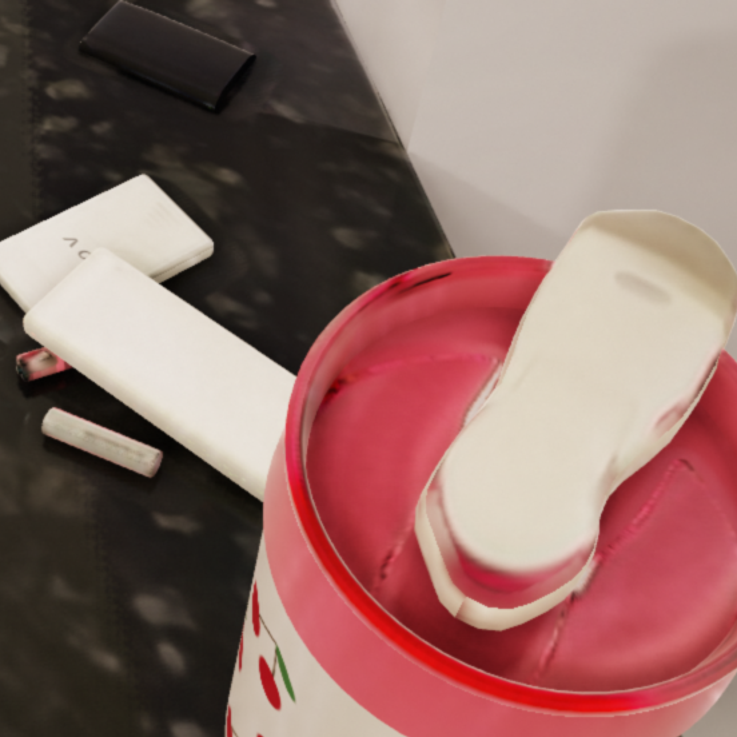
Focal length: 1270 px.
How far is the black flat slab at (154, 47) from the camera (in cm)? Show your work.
Physical span ≈ 7.1 cm
Endpoints: (97, 23), (234, 82)
Span in the image = √((234 - 97)² + (82 - 23)²) = 149 px
Depth = focal length × physical span / span in the image = 1270 × 7.1 / 149 = 60.5 cm
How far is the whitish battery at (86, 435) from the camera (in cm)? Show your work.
Physical span ≈ 4.5 cm
Endpoints: (44, 418), (159, 465)
Span in the image = √((159 - 44)² + (465 - 418)²) = 124 px
Depth = focal length × physical span / span in the image = 1270 × 4.5 / 124 = 46.1 cm
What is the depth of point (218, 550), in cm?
44.3
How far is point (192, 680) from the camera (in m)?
0.41
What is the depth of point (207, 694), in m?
0.41
